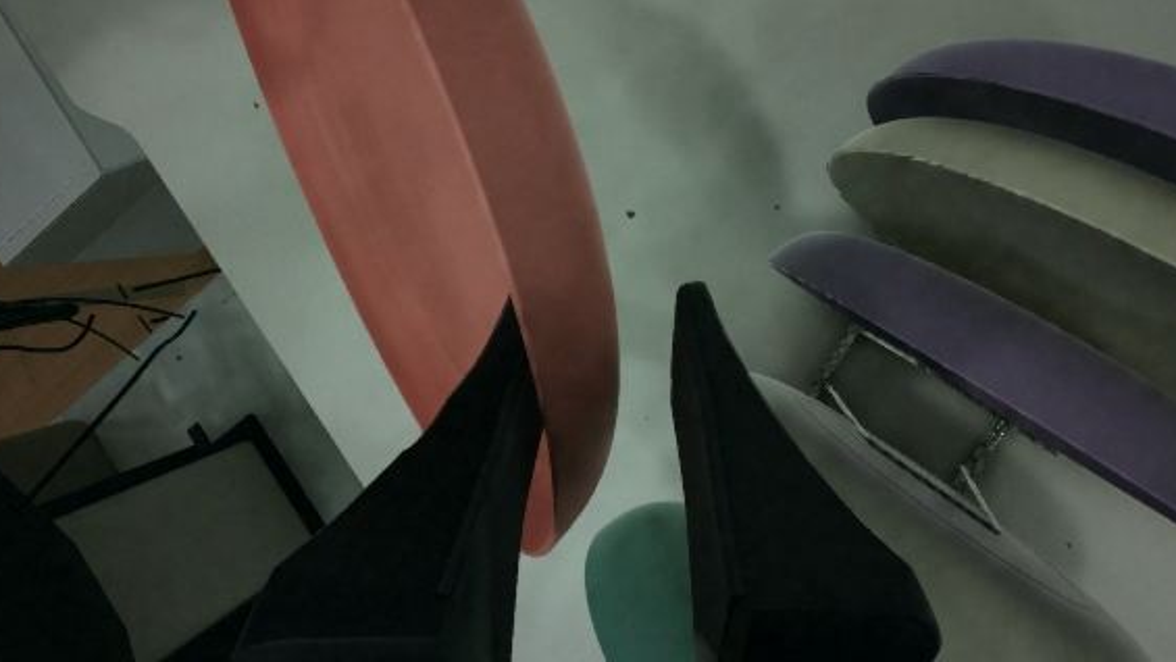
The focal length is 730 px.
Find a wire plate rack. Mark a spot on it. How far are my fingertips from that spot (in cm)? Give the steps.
Where the fingertips would meet: pixel (610, 315), depth ~ 14.2 cm
Wire plate rack: pixel (991, 525), depth ~ 27.2 cm
Ahead = object depth - fingertip depth = 27.2 - 14.2 = 13.0 cm
Right of the fingertips ~ 13.8 cm
Down from the fingertips ~ 9.1 cm
Straight-line distance = sqrt(ahead**2 + right**2 + down**2) = sqrt(13.0**2 + 13.8**2 + 9.1**2) = 21.0 cm
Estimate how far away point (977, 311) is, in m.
0.199
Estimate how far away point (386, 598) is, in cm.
7.3
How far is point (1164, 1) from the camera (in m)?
0.343
